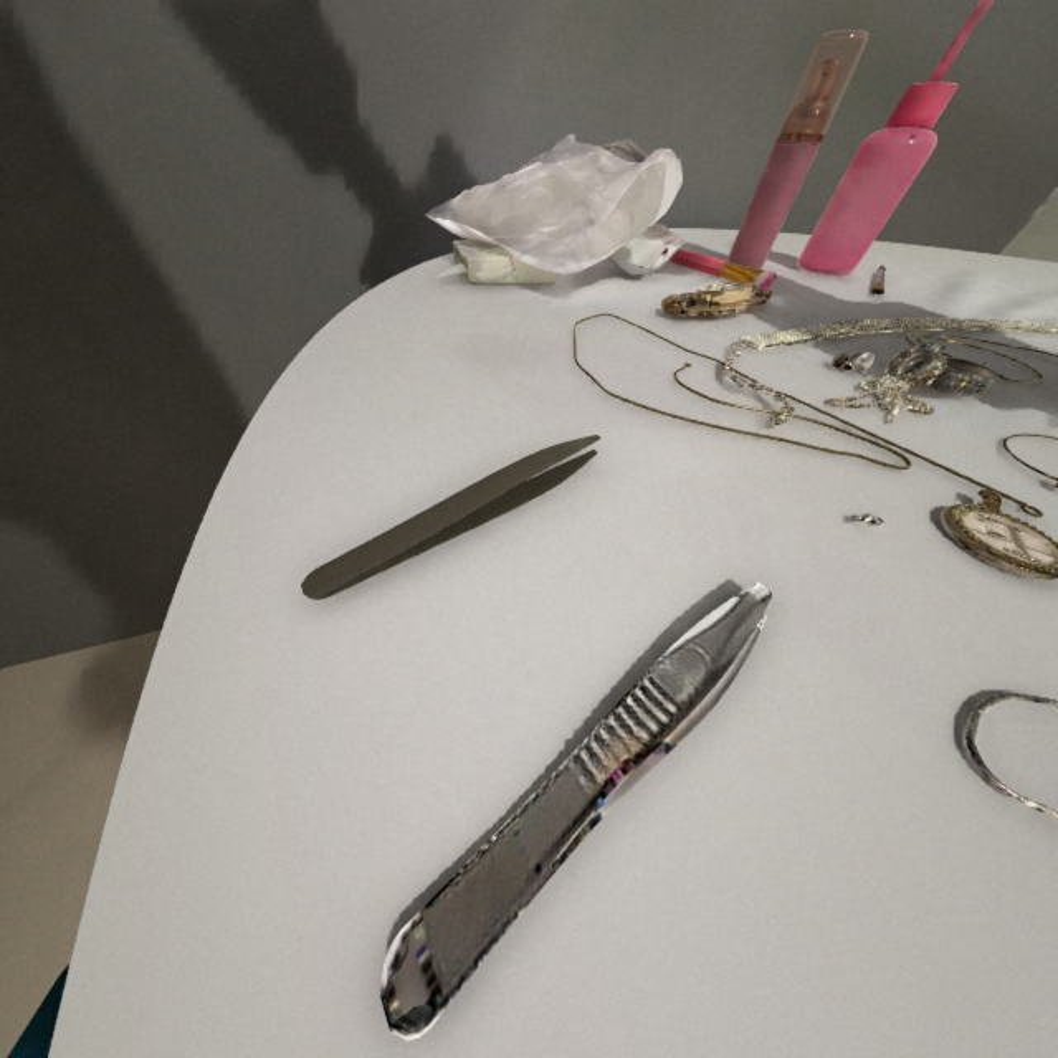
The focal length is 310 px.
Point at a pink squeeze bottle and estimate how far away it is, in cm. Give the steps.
Pixel: (860, 215)
Endpoints: (840, 182), (890, 216)
Size in pixels = sqrt((890 - 840)^2 + (216 - 182)^2) = 60 px
True size: about 5.3 cm
Depth = focal length * true size / size in pixels = 310 * 5.3 / 60 = 27.4 cm
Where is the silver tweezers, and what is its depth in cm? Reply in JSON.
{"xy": [638, 719], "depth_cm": 5.4}
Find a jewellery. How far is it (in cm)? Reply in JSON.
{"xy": [986, 771], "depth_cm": 5.3}
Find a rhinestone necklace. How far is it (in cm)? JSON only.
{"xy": [822, 329], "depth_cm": 19.6}
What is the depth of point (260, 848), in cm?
4.5
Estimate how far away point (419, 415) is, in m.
0.118
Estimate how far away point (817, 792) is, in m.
0.051
